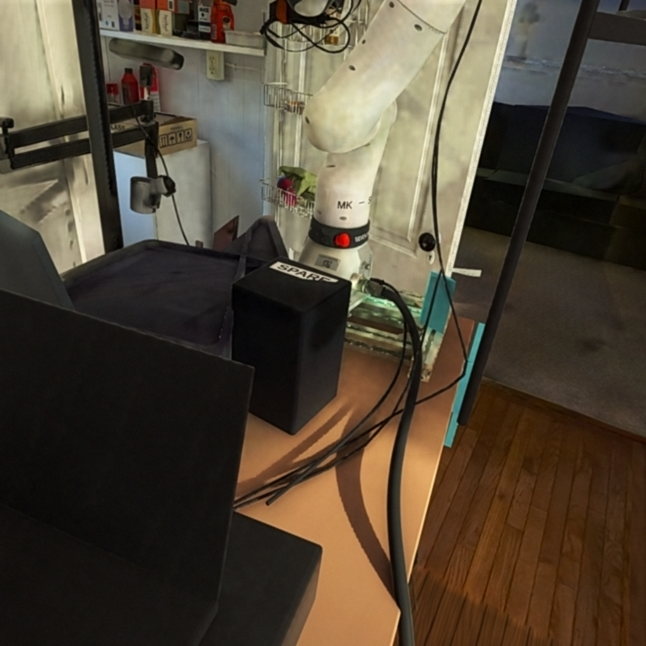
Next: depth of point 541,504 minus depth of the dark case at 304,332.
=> It's 1057 mm deeper.
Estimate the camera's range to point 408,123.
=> It's roughly 1439 mm from the lens.
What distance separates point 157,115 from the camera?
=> About 2099 mm from the camera.
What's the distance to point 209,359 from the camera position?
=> 381 mm or so.
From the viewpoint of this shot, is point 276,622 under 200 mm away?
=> no
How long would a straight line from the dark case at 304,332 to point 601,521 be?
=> That's roughly 1527 mm.
